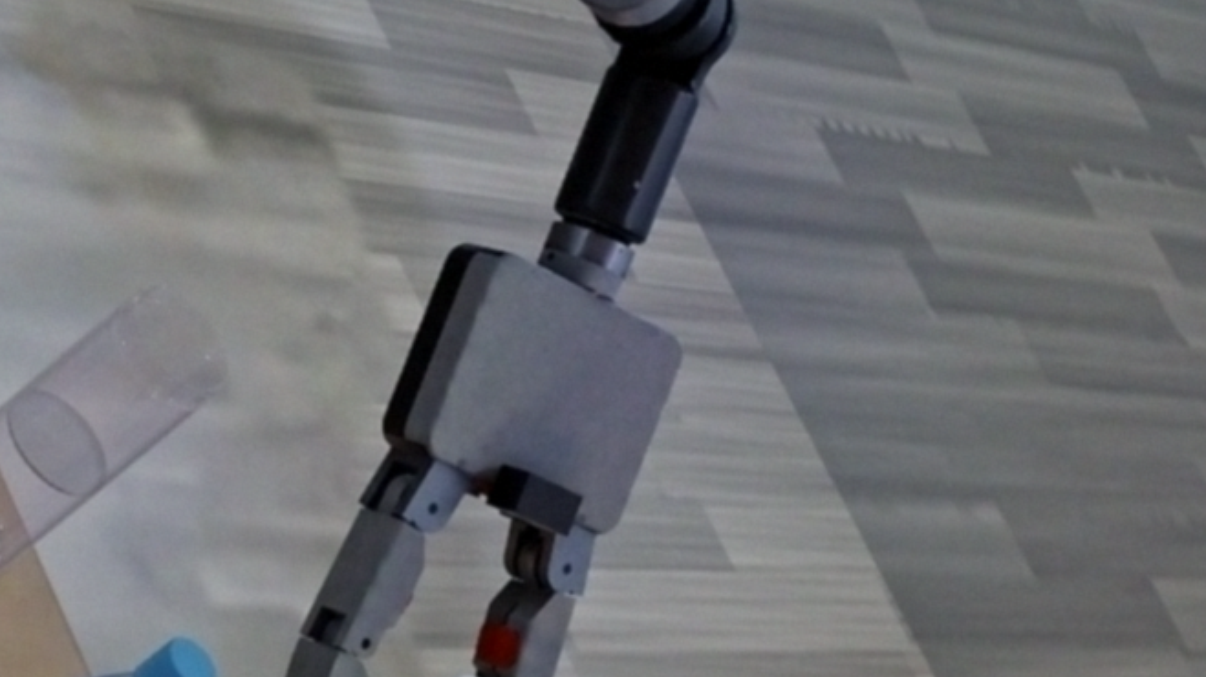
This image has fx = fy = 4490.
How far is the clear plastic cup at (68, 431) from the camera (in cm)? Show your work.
Physical span ≈ 6.9 cm
Edge pixels: (28, 382), (111, 482)
Span in the image = sqrt((111 - 28)^2 + (482 - 382)^2) = 130 px
Distance from the camera = focal length * physical span / span in the image = 4490 * 6.9 / 130 = 238.3 cm
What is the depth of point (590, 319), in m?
2.321
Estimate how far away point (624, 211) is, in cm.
231.5
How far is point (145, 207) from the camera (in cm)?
421.7
